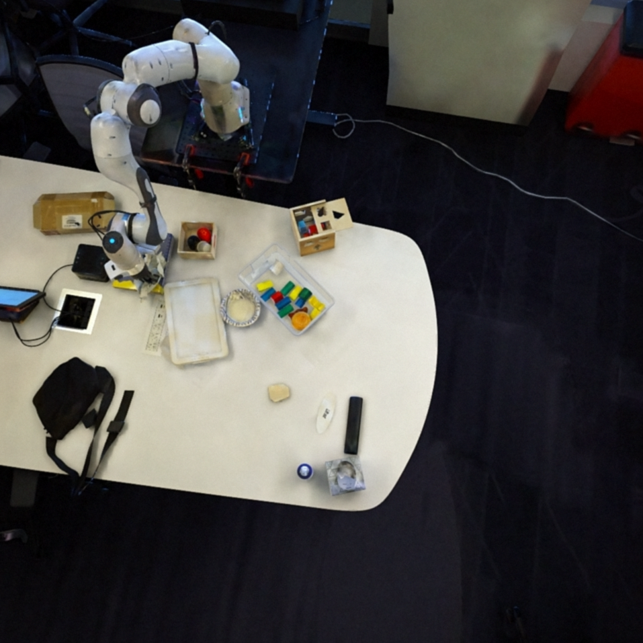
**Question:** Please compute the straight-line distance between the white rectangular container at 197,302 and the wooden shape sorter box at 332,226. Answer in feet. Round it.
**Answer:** 2 feet.

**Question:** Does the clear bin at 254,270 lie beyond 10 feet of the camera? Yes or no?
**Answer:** No.

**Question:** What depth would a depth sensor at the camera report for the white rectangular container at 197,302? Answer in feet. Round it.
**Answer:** 7 feet.

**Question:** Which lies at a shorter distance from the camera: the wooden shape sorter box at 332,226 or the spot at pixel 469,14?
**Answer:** The wooden shape sorter box at 332,226.

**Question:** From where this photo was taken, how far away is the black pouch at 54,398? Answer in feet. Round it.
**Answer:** 6 feet.

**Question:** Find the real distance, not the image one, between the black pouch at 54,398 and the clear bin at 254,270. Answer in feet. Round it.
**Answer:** 3 feet.

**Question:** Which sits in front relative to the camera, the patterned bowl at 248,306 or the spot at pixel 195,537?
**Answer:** The patterned bowl at 248,306.

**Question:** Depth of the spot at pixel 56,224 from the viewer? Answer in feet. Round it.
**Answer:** 7 feet.

